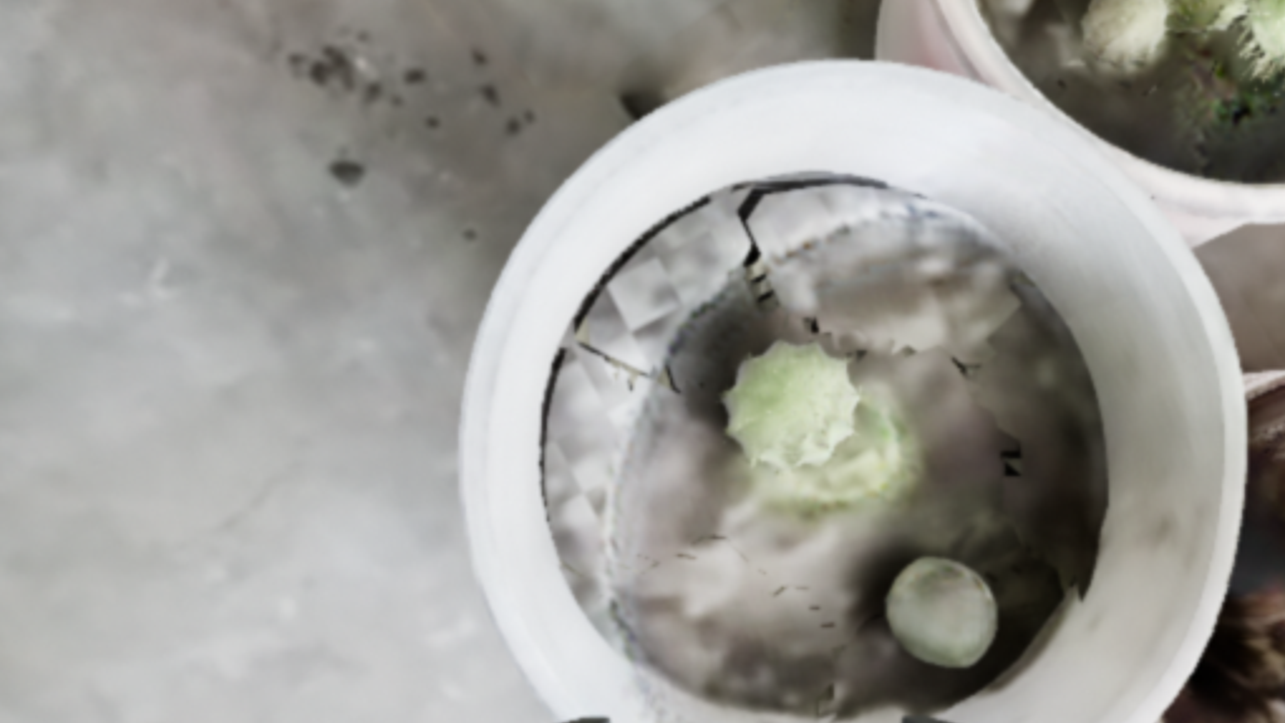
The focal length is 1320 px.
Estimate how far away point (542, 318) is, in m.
0.190
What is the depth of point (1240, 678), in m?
0.239
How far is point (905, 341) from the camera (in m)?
0.214
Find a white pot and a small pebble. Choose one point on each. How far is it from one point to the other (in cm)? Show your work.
White pot: at (1029, 190), depth ≈ 20.1 cm
Small pebble: at (951, 626), depth ≈ 20.2 cm
Offset in the image plane ≈ 6.7 cm
Depth offset = 20.2 - 20.1 = 0.1 cm
Straight-line distance = sqrt(offset in the image plane^2 + depth offset^2) = sqrt(6.7^2 + 0.1^2) = 6.7 cm
